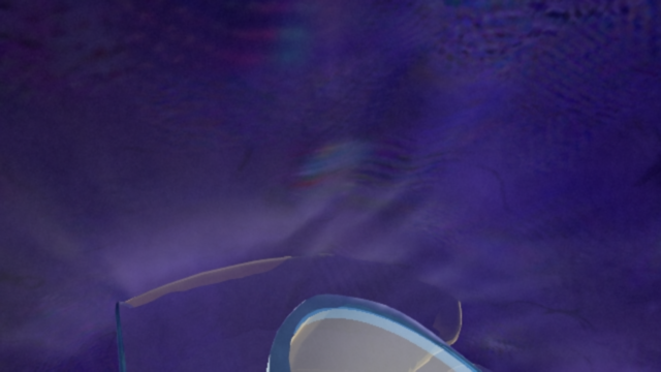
What depth does the camera see the point at x=3, y=274 at, in centimetres? Return JSON. -> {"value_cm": 6.4}
Could you estimate how far the point at x=398, y=152 is from the camera, in centimetres? Return JSON. -> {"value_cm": 6.8}
Where along the depth axis is the point at x=246, y=244, counting from the camera, in centimetres? Return JSON. -> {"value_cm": 10.2}
What's the distance from my viewpoint to the point at x=449, y=136, in centimetres? Return JSON. -> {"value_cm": 6.4}
What's the 3D distance the point at x=423, y=202 to the point at x=398, y=152, in centimetres? Return JSON. -> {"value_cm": 1.7}
Find the distance between the point at x=423, y=202 and the camera. Answer in centimetres. Return JSON. -> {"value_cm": 8.1}
